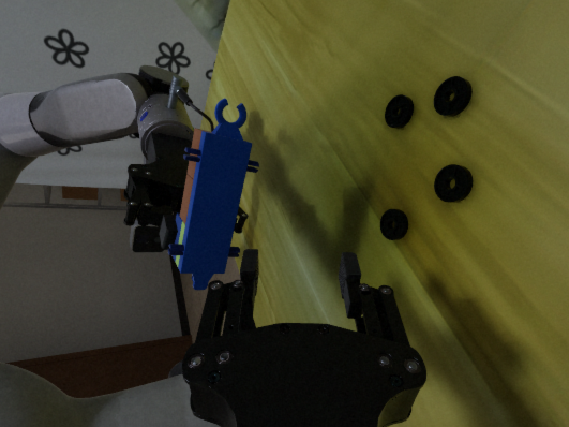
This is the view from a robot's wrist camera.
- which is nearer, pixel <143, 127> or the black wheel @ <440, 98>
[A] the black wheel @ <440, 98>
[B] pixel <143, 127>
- [A] the black wheel @ <440, 98>
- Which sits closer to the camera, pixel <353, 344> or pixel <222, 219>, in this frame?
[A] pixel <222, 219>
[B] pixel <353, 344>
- [B] pixel <353, 344>
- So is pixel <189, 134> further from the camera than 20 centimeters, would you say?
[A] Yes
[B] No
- [A] Yes
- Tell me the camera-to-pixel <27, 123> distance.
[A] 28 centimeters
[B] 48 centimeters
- [B] 48 centimeters
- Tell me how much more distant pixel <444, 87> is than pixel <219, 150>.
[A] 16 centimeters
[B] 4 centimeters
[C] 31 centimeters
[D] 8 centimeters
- [B] 4 centimeters
